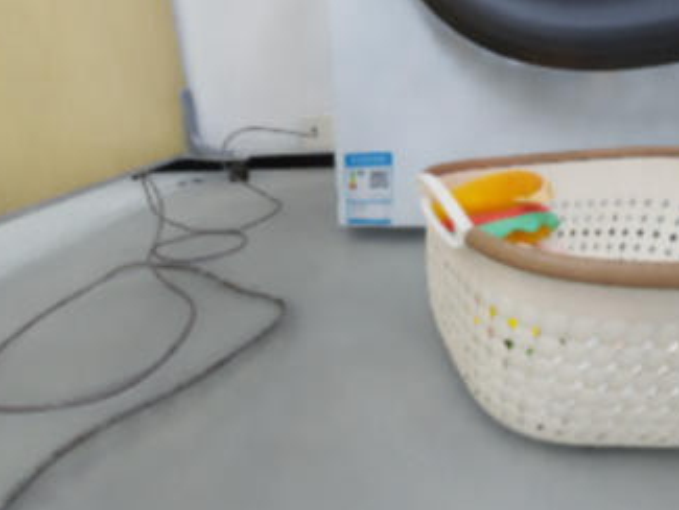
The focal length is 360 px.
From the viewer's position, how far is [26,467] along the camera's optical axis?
0.26m

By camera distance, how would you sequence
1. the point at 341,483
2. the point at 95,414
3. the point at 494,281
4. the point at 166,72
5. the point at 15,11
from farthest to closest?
the point at 166,72 → the point at 15,11 → the point at 95,414 → the point at 341,483 → the point at 494,281

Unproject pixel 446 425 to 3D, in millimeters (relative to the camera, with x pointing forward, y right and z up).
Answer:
(287, 76, -124)

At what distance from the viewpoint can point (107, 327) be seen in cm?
40.1

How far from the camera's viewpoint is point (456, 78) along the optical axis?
0.45m

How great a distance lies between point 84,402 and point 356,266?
0.34m

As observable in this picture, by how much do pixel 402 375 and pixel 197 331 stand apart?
0.718 feet

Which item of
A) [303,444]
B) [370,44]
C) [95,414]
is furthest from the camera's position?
[370,44]

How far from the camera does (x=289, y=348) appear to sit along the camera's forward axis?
0.36 metres

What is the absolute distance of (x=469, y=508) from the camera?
9.31 inches

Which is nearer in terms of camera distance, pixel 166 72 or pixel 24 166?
pixel 24 166

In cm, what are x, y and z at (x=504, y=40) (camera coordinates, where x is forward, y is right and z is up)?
(36.5, 16.1, 21.5)

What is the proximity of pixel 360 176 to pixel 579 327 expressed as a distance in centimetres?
36.5

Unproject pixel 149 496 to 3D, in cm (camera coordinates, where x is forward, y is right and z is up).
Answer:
(23.9, -12.7, -15.8)

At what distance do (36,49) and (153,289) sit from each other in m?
0.48

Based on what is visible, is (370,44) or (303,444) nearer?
(303,444)

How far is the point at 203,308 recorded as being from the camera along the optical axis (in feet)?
1.41

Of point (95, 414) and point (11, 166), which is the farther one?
point (11, 166)

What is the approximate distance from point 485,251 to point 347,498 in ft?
0.57

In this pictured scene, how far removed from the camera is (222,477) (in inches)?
9.88

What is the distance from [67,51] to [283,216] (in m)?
0.50

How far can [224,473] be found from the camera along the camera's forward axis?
0.832ft

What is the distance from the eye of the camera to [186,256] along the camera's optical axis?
55.8 centimetres
